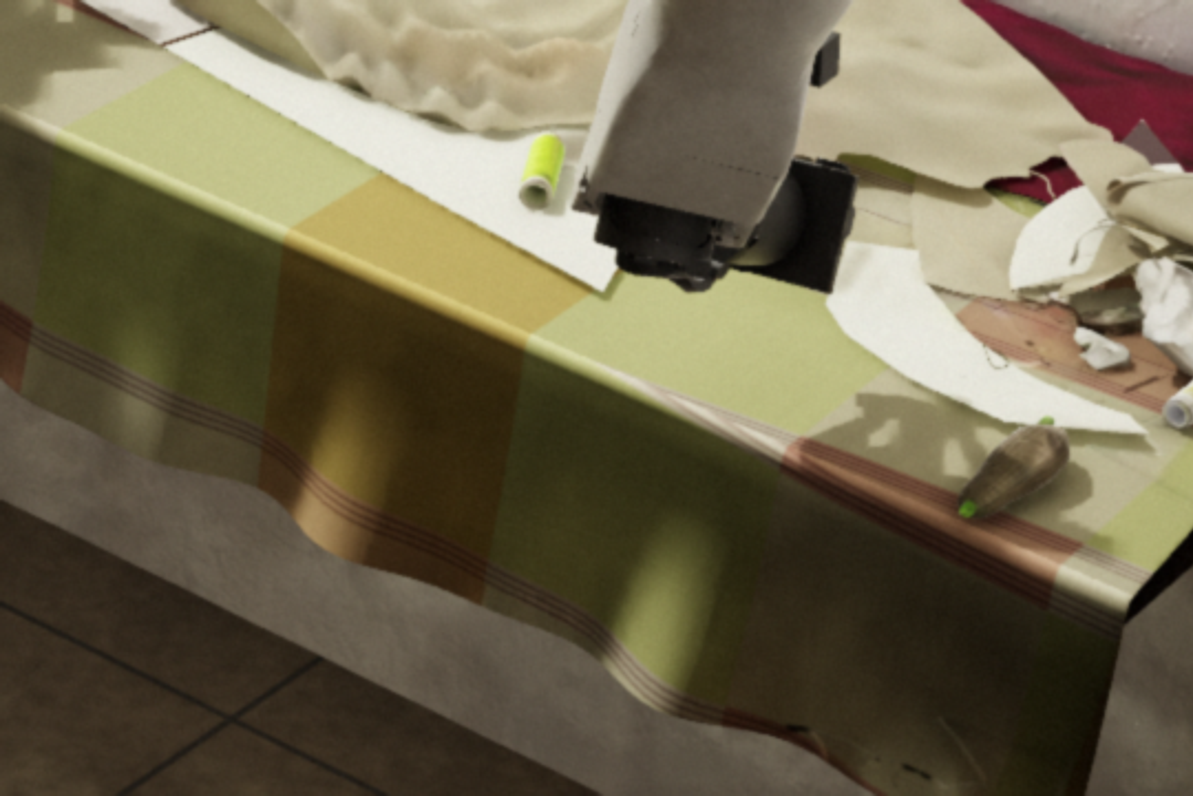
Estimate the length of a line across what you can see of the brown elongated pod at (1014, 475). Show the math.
Real size ≈ 3.2 cm
Edge pixels: (994, 450), (1029, 493)
Apparent size = √((1029 - 994)² + (493 - 450)²) = 55 px
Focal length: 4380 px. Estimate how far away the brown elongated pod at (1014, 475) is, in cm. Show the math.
Distance = focal length · real size / apparent size = 4380 · 3.2 / 55 = 254.8 cm
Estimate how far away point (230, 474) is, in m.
2.653
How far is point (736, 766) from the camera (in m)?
3.283
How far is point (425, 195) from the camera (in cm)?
260.7
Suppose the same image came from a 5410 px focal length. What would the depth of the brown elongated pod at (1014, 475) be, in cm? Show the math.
Distance = focal length · real size / apparent size = 5410 · 3.2 / 55 = 314.8 cm
